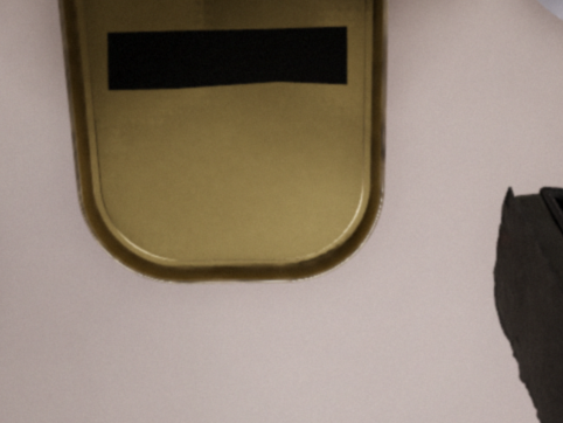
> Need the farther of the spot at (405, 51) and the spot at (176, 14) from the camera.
spot at (405, 51)
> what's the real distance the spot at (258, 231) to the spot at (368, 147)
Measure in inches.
1.0
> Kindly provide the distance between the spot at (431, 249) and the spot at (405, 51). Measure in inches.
2.0
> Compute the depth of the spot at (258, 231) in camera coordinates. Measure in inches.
5.8
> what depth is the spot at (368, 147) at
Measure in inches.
5.6
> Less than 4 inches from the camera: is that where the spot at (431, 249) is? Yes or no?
No.
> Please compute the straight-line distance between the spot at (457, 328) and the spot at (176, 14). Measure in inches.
4.5
